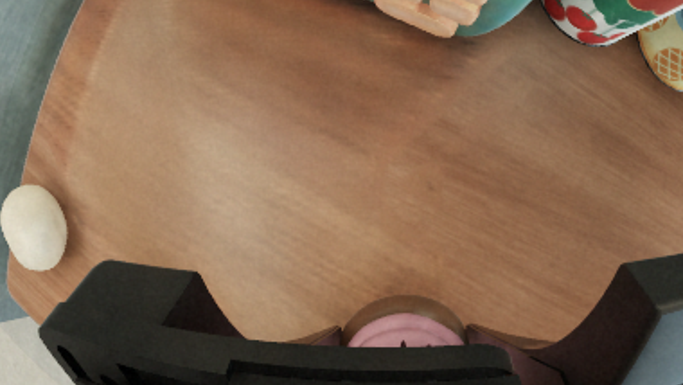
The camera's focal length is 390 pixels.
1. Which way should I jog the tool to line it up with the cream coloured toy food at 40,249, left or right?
Left
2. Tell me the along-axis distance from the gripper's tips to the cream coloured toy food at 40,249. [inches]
Approx. 0.3 in
